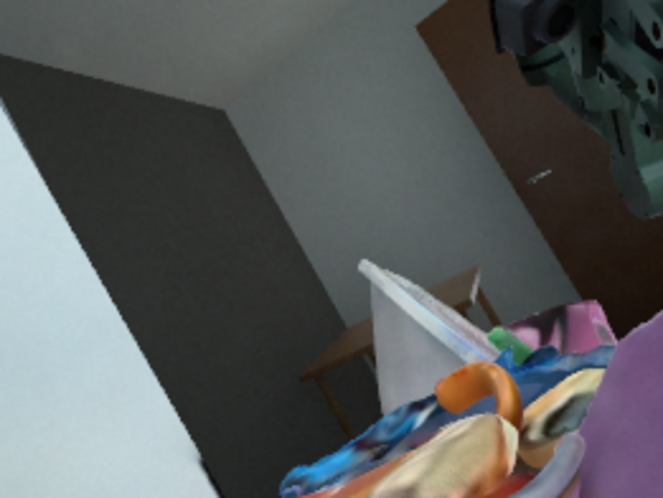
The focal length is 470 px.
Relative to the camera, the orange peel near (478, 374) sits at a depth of 17.1 centimeters.
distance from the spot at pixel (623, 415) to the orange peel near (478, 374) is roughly 8.4 centimeters
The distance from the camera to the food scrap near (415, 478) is 11.5 centimeters.
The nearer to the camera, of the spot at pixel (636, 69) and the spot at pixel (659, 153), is the spot at pixel (636, 69).
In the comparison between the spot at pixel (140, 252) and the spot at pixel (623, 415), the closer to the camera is the spot at pixel (623, 415).
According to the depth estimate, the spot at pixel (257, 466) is 181.0 centimeters from the camera.
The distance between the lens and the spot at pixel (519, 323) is 47.6 centimeters.
